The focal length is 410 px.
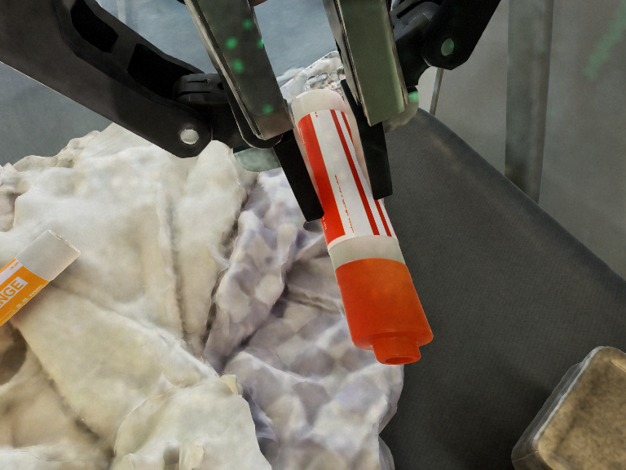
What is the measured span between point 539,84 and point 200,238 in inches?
8.92

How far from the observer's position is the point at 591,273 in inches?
8.56

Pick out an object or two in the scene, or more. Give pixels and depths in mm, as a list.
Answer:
- orange marker (47, 267): 170 mm

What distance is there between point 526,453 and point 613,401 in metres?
0.03

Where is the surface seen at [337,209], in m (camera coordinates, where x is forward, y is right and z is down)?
(0.140, 0.008, -0.009)

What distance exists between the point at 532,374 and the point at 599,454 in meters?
0.07

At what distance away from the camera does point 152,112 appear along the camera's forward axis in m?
0.10

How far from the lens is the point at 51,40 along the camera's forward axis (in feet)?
0.28

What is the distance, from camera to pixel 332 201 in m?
0.14

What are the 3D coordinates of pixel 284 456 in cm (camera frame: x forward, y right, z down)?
(14.6, -1.0, 7.8)

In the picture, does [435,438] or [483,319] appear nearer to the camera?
[435,438]

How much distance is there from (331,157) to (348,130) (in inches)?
0.78

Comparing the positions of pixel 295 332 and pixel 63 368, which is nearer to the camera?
pixel 63 368

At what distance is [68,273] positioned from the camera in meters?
0.18

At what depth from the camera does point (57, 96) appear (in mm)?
1718

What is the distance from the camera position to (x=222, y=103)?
109mm

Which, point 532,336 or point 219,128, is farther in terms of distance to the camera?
point 532,336

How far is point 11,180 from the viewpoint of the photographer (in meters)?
0.29
